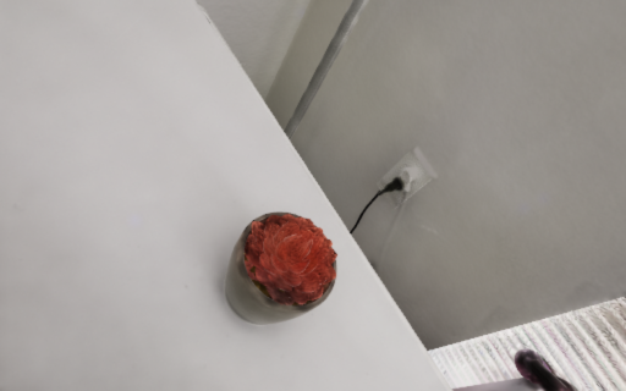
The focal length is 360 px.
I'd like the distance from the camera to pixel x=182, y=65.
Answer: roughly 323 mm
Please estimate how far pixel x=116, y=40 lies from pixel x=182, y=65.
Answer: roughly 54 mm
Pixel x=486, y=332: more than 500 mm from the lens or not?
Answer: yes
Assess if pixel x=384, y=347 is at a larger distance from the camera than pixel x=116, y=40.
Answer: no
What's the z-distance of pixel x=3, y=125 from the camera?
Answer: roughly 229 mm
